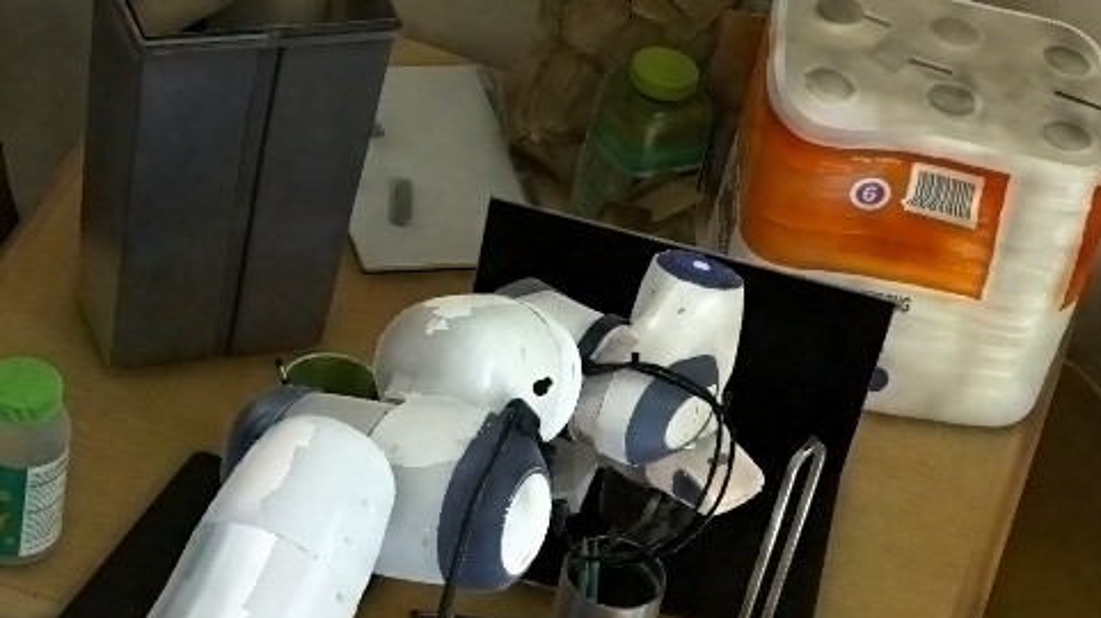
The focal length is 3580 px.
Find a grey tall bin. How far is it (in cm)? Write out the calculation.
Position in the image: (250, 143)
Edge pixels: (82, 186), (359, 186)
Size in the image = 359 - 82 = 277 px
Actual size ≈ 23.4 cm
Depth = focal length × actual size / size in the image = 3580 × 23.4 / 277 = 302.4 cm
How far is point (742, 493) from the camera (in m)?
2.761
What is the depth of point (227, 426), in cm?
300.8
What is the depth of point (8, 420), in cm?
273.4
